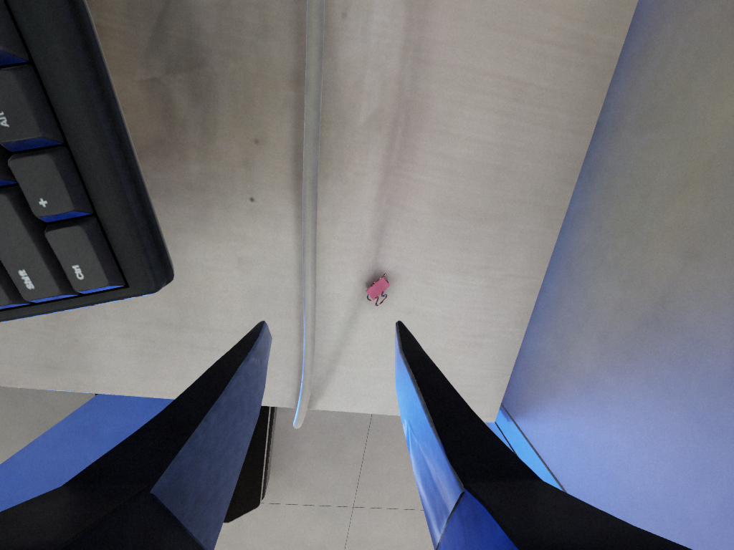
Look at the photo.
Input: Where along the depth axis is the point at 542,432, counting from the camera?
Output: I'd estimate 204 millimetres.
Input: How far is the point at 185,38 located from the point at 557,108?
Output: 215 millimetres
Input: Measure how far the point at 2,11 and the point at 593,169 are from each other.
Output: That's roughly 272 millimetres.
Input: Does the point at 593,169 sit beyond the 80 millimetres mark from the camera? Reply YES or NO.
Output: YES
Input: Of the two, the point at 557,108 and the point at 185,38, which is closest to the camera?
Output: The point at 185,38 is nearer.
Input: Depth reading at the point at 425,276?
Output: About 204 millimetres.
Input: Could you estimate how far the point at 2,11 is from the camera?
Output: The camera is 86 millimetres from the point at 2,11.
Input: Along the viewing direction, how far away is the point at 435,187?
Output: 188 millimetres or so.
